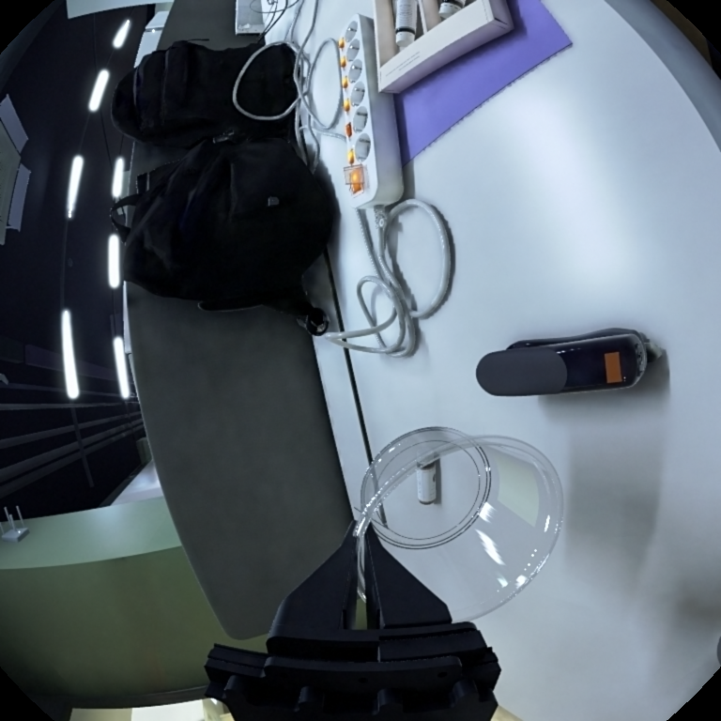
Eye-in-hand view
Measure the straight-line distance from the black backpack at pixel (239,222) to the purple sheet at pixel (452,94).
About 376mm

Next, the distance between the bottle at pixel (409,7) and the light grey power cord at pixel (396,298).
About 378mm

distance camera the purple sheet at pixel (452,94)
About 247mm

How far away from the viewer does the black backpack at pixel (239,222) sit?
About 479mm

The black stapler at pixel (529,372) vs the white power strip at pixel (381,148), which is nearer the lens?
The black stapler

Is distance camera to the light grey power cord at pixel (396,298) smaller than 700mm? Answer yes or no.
Yes

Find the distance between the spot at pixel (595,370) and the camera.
About 156mm

